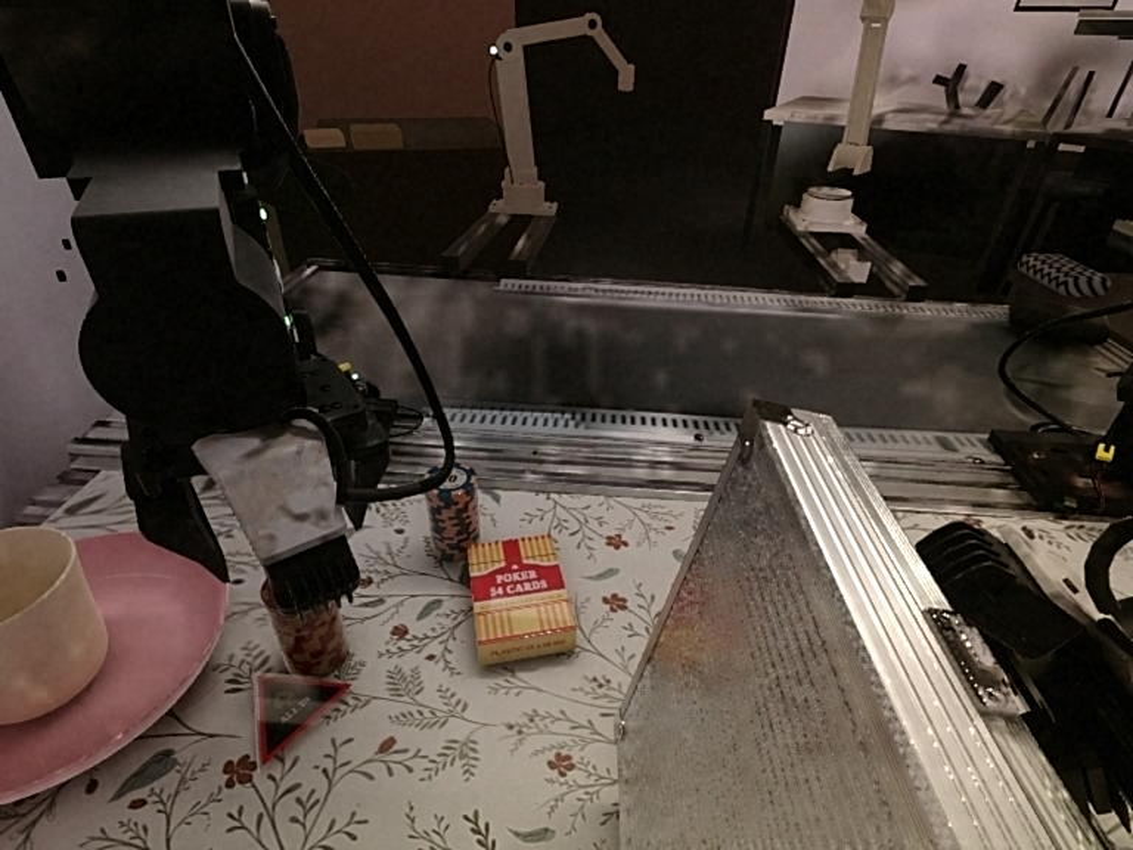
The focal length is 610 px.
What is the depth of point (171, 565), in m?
0.452
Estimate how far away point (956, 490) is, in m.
0.567
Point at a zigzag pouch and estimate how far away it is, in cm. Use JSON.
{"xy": [1093, 285], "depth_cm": 96.7}
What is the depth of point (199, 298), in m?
0.181
